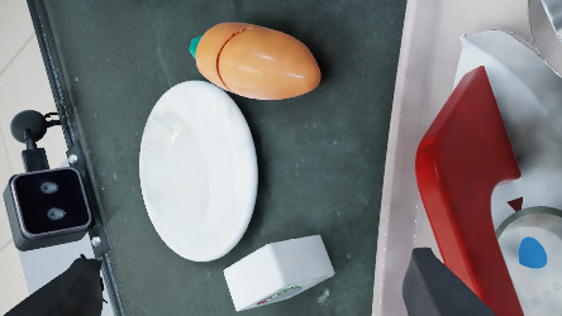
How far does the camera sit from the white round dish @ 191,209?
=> 44.3 cm
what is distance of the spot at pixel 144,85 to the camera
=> 47.4 cm
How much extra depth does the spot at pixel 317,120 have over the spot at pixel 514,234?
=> 11.4 cm
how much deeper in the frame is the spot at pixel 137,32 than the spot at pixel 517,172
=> 21.3 cm
